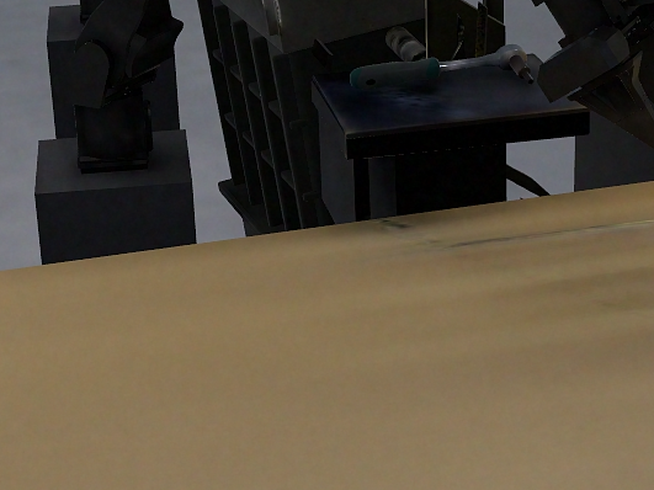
Prompt: How far away from the viewer does the point at x=72, y=188 sit?
A. 1.72 m
B. 3.67 m
Response: A.

Prompt: From where this photo was taken, how far away is the point at x=304, y=138?
A. 15.97 m
B. 8.00 m
C. 4.00 m
D. 2.01 m
Response: D.

Prompt: Which lies at the greater depth: the ratchet wrench at x=357, y=80 or the point at x=650, y=123?
A. the point at x=650, y=123
B. the ratchet wrench at x=357, y=80
Response: B.

